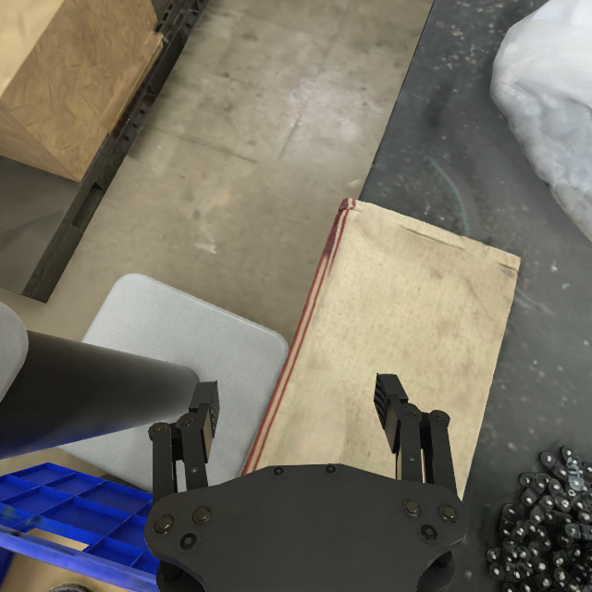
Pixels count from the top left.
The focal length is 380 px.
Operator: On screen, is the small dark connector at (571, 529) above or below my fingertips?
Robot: below
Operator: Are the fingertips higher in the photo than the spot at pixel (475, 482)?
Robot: yes
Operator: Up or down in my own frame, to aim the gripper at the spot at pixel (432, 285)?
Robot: down
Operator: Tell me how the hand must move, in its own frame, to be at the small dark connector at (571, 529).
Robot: right: 0.190 meters, then down: 0.144 meters, then forward: 0.018 meters
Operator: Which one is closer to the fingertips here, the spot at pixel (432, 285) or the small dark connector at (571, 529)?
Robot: the spot at pixel (432, 285)
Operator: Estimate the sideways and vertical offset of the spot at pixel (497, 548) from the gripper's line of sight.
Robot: right: 0.143 meters, then down: 0.164 meters
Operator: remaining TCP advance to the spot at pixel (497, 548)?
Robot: 0.019 meters
